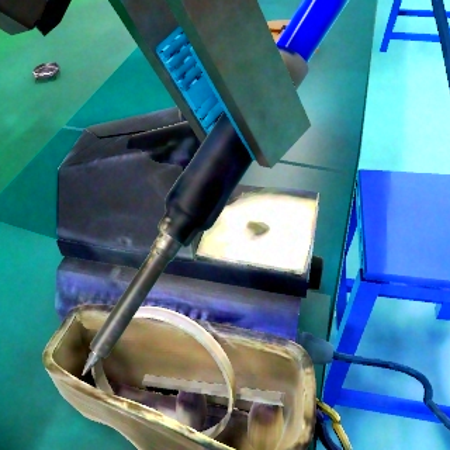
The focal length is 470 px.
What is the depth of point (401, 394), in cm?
103.4
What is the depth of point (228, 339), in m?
0.25
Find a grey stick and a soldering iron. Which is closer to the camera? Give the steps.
Grey stick: at (173, 387), depth ≈ 27.1 cm
Soldering iron: at (197, 196), depth ≈ 16.0 cm
Compare the depths: 16.0 < 27.1
Closer to the camera: soldering iron
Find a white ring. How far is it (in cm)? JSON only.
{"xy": [186, 321], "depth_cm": 24.5}
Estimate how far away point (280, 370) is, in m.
0.26
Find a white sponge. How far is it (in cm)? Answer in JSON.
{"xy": [286, 231], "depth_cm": 26.4}
